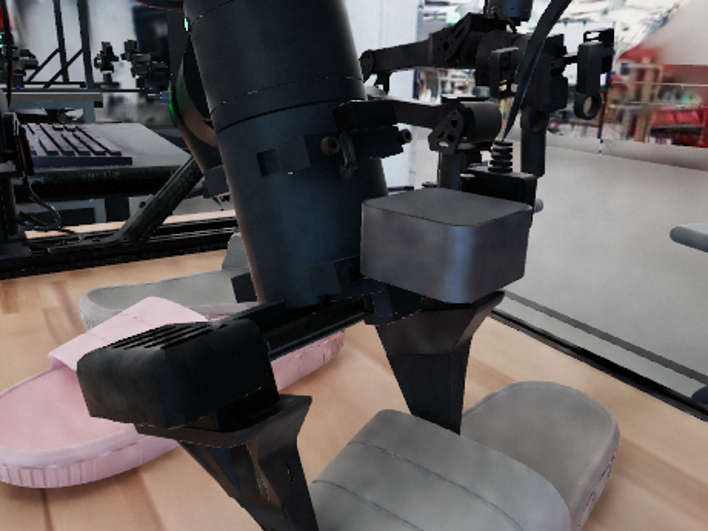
Prompt: What distance separates the keyboard at <82, 150> from the camera?
A. 2038 millimetres B. 4395 millimetres C. 945 millimetres D. 9479 millimetres
Response: C

Prompt: What distance separates the spot at pixel <307, 336> from the camera?
A. 64 millimetres B. 118 millimetres C. 217 millimetres D. 35 millimetres
Response: C

Prompt: What distance separates the spot at pixel <23, 162> from the camera?
A. 273 millimetres B. 125 millimetres C. 598 millimetres
Response: C

Prompt: What distance separates the spot at pixel <373, 500> from the camera?
A. 110 millimetres B. 76 millimetres C. 160 millimetres D. 232 millimetres
Response: D

Prompt: What distance separates the spot at pixel <553, 16> from the camera?
A. 688 millimetres B. 363 millimetres C. 192 millimetres D. 101 millimetres
Response: C

Prompt: What distance separates the spot at pixel <427, 473> from the camera?
A. 239 millimetres B. 382 millimetres
Response: A

Prompt: Camera distance of the spot at pixel <293, 287>?
A. 209 millimetres B. 456 millimetres C. 992 millimetres
Response: A

